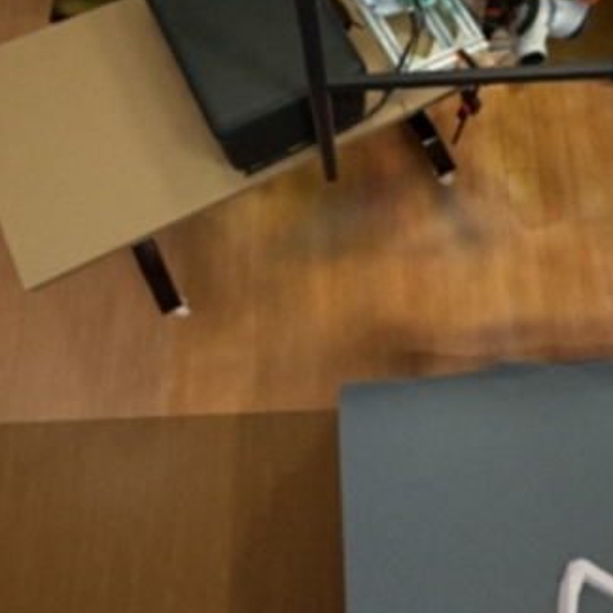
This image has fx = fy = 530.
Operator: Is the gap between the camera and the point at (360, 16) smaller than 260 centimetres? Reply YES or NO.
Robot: YES
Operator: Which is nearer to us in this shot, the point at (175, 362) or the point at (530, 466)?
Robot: The point at (530, 466)
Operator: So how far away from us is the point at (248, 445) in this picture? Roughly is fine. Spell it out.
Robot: One hundred ninety-four centimetres
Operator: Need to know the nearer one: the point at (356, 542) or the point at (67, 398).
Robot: The point at (356, 542)
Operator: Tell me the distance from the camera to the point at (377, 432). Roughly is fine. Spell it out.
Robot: One hundred sixteen centimetres
